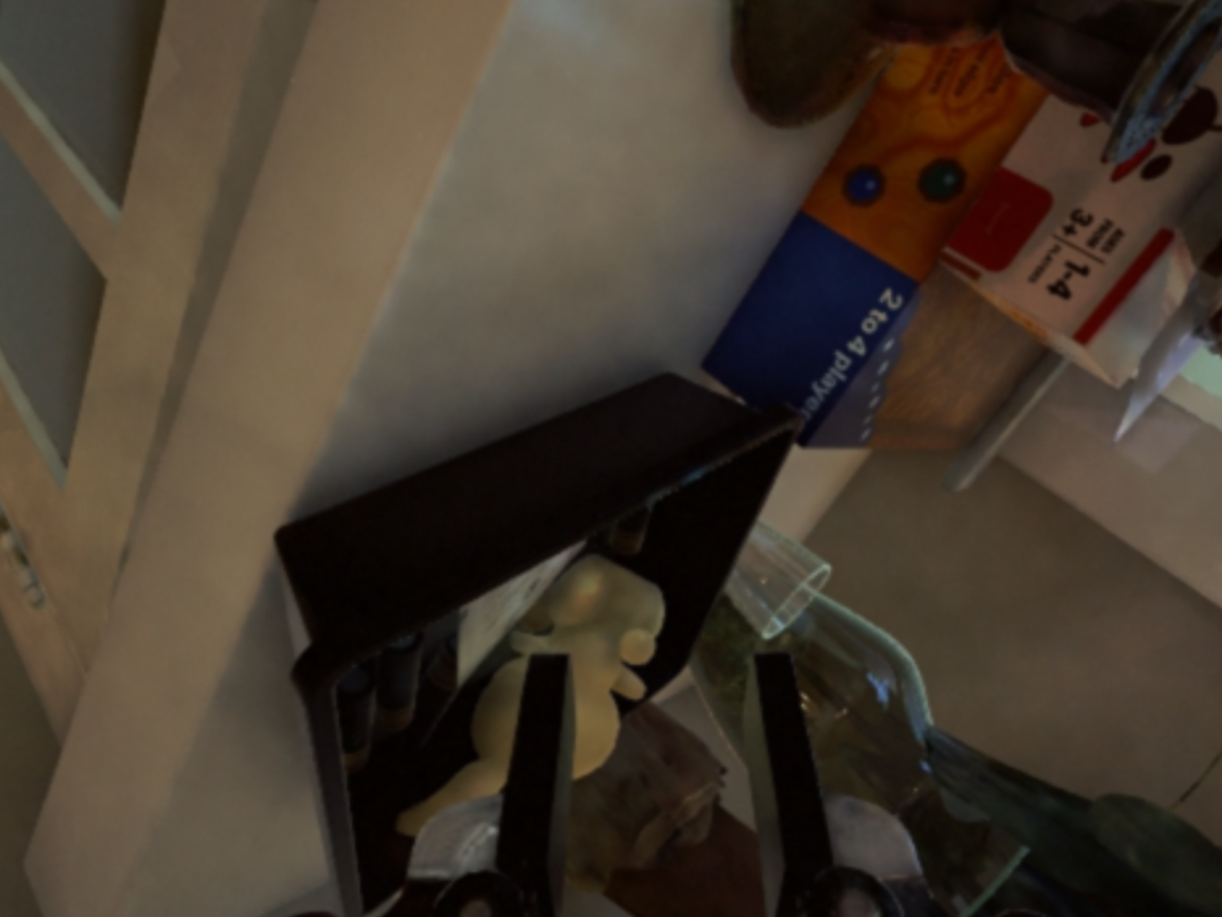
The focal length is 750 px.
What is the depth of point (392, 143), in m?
0.16
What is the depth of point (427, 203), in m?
0.16
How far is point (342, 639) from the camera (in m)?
0.15
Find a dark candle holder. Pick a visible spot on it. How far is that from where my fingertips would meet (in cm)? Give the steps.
Where the fingertips would meet: pixel (659, 686), depth ≈ 13.5 cm
Dark candle holder: pixel (800, 40), depth ≈ 19.1 cm
Forward = object depth - fingertip depth = 19.1 - 13.5 = 5.6 cm
Right of the fingertips ≈ 3.7 cm
Down from the fingertips ≈ -14.8 cm
Straight-line distance = sqrt(forward^2 + right^2 + down^2) = sqrt(5.6^2 + 3.7^2 + (-14.8)^2) = 16.3 cm
